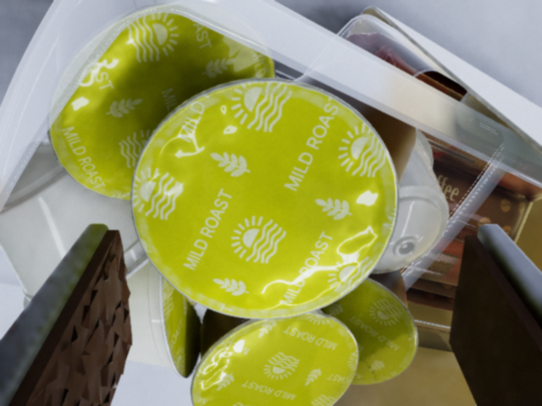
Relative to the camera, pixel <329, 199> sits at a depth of 4 inches.
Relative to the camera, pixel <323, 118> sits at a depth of 4 inches.
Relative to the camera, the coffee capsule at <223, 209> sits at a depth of 4 inches.
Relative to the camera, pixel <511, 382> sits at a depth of 3 inches.
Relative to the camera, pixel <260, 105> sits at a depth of 4 inches.
